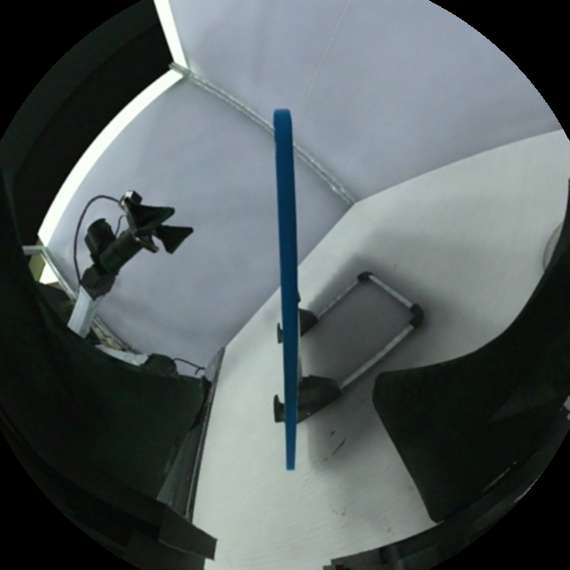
Counting only the direction the gripper points, the whiteboard stand at (320, 393) is ahead of the jaw tips by 2 inches.
The lateral move that lines the hand up with the whiteboard stand at (320, 393) is 1 inch to the right.
The side offset from the fingertips to the spot at (483, 183) works out to 10 inches to the right.
Of the spot at (439, 314) and the spot at (334, 435), the one the claw is nearest to is the spot at (334, 435).
Along where the gripper points, the separation between its tips and the spot at (483, 183) is 5 inches.
